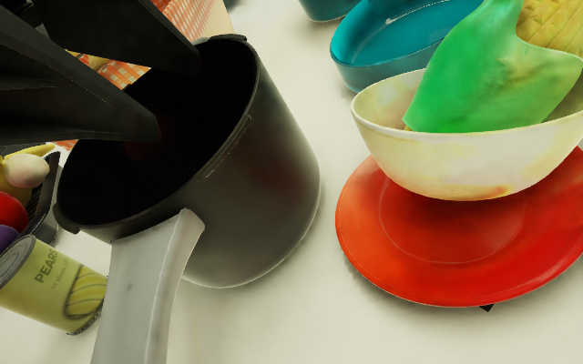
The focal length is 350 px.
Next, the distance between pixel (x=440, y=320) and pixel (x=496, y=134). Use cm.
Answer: 7.0 centimeters
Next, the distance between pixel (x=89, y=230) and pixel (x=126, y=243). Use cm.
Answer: 1.7 centimeters
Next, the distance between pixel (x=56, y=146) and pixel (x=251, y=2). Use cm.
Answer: 45.7 centimeters
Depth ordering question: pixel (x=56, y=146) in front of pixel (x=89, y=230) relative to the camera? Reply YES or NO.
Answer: NO
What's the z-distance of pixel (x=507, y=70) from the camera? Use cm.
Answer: 11.2 centimeters
